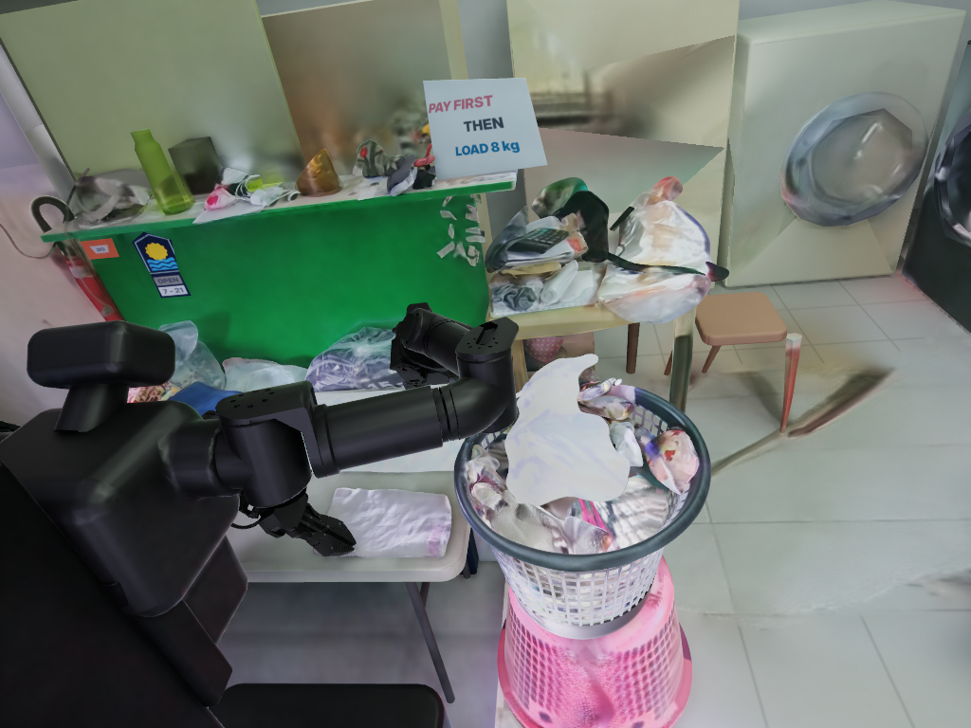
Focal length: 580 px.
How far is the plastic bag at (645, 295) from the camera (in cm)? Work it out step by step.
Physical size: about 26.5 cm
Opposite edges: (598, 290), (700, 301)
Size in the image = sqrt((700 - 598)^2 + (301 - 290)^2) = 103 px
Depth = focal length * physical size / size in the image = 580 * 26.5 / 103 = 149.2 cm
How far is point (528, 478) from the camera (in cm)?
99.7
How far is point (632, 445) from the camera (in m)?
1.016
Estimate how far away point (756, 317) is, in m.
1.910
